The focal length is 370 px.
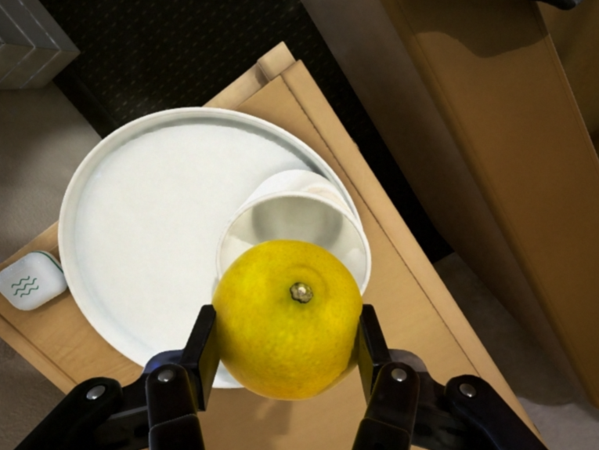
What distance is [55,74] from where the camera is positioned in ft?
2.631

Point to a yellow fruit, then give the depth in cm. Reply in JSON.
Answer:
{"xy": [278, 298], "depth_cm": 13.1}

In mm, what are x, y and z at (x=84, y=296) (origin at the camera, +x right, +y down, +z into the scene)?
(-196, 66, 342)

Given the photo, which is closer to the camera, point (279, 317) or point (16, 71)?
point (279, 317)

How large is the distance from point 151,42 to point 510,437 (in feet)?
3.510

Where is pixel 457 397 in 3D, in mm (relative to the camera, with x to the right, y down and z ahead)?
(44, 48, 104)

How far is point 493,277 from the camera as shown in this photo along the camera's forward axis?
59.2cm

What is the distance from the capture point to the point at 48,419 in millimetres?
98

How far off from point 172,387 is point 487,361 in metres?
0.356

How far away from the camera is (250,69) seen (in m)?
0.316

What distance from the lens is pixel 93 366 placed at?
0.388 m

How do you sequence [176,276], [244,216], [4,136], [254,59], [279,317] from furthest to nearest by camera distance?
[254,59] > [4,136] > [176,276] > [244,216] > [279,317]

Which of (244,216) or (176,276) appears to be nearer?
(244,216)

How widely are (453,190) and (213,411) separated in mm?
392

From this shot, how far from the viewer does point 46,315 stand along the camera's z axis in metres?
0.368

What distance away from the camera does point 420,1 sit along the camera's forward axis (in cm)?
29.6

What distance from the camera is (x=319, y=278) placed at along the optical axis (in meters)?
0.138

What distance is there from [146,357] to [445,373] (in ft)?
0.985

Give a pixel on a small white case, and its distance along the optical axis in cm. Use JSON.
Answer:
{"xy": [46, 273], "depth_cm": 32.8}
